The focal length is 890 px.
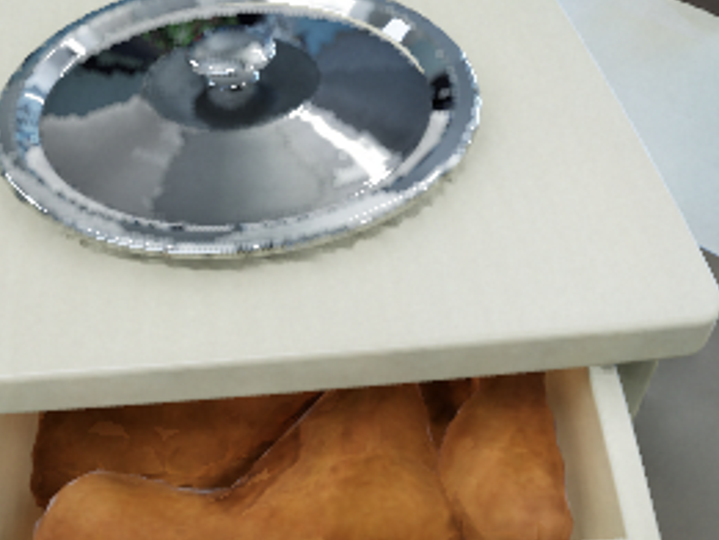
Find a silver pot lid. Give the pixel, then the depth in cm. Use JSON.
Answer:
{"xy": [230, 119], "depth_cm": 16.4}

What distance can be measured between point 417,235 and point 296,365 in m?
0.032

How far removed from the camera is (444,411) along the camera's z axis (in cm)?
18.2

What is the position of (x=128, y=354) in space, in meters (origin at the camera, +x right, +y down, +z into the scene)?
(-0.035, 0.012, 0.130)

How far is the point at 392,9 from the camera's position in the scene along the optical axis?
196 millimetres

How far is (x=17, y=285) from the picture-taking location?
0.139m

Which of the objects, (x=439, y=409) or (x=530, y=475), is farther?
(x=439, y=409)

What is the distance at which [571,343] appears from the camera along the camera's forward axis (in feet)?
0.447

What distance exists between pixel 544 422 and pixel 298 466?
0.045 metres

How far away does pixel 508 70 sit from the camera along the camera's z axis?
185 millimetres

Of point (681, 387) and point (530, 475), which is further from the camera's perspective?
point (681, 387)

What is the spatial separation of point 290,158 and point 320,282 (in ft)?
0.095

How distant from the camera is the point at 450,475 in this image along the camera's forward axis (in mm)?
155

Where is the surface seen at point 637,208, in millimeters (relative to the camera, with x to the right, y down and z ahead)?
(50, -11, 155)

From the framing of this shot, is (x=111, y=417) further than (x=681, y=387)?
No

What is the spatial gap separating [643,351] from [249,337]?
63 millimetres

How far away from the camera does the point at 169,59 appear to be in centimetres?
17.9

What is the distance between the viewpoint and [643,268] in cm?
14.5
